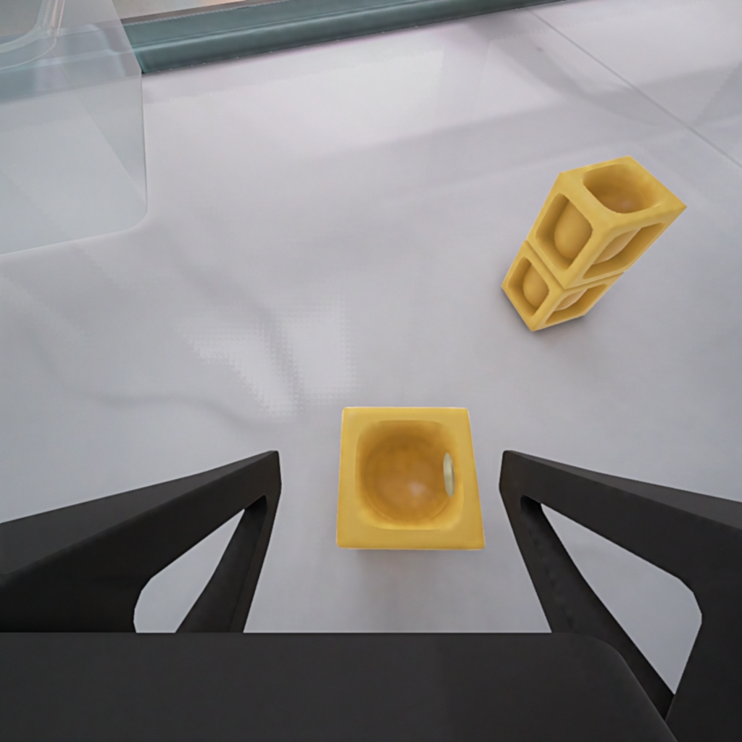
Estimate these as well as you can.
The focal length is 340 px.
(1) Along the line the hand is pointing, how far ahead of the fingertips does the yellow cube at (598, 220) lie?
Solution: I'd say 8.1 centimeters.
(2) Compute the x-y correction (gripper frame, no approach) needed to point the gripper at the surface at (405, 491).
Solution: Move 0.6 centimeters to the right and 1.4 centimeters down.
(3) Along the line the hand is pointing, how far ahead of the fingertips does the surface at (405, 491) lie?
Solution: I'd say 0.8 centimeters.
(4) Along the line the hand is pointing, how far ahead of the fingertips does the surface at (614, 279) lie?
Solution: I'd say 11.9 centimeters.
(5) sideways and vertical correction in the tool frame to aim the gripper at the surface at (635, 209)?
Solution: The alignment correction needed for the surface at (635, 209) in the gripper's frame is 13.1 centimeters to the right and 9.0 centimeters up.
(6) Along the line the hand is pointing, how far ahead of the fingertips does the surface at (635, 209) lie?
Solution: I'd say 9.8 centimeters.
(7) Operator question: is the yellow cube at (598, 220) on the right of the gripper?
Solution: yes
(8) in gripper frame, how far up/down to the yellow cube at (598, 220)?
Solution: Go 8.3 centimeters up.
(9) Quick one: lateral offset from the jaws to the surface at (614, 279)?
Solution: Approximately 14.1 centimeters to the right.
